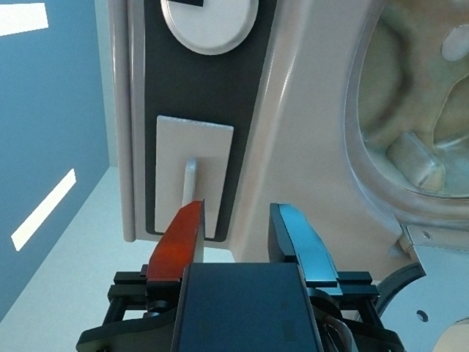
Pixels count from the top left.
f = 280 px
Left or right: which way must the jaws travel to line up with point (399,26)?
right
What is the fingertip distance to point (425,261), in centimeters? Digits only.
15.8
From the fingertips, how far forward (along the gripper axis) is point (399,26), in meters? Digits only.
0.165
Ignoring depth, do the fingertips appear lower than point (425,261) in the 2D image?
no
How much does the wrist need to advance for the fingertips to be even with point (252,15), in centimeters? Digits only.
5.7
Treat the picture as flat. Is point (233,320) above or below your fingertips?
below
